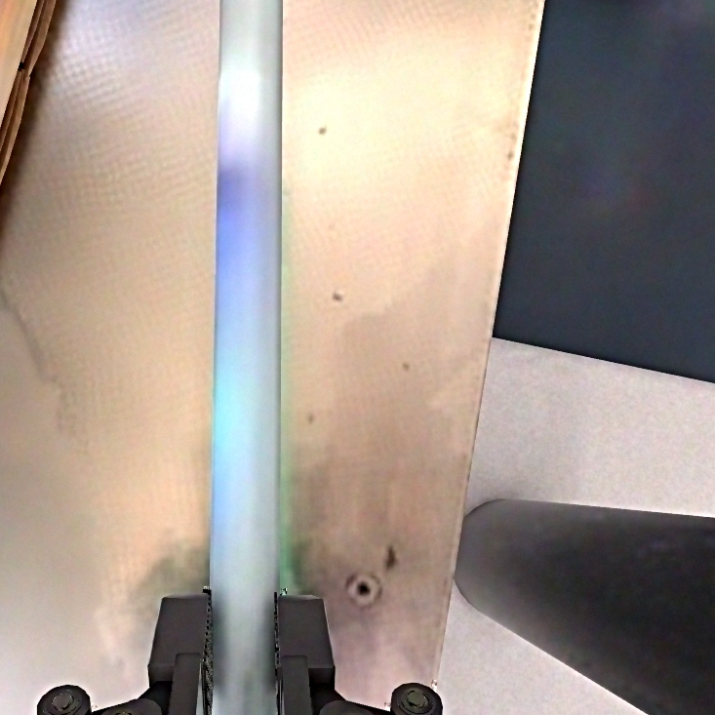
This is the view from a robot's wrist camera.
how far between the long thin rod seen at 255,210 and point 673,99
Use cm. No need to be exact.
125

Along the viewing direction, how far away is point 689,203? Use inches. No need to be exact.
47

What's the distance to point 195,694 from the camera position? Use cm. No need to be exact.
11

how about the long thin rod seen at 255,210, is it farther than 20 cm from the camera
no

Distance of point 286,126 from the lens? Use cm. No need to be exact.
22

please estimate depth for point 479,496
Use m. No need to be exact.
0.83

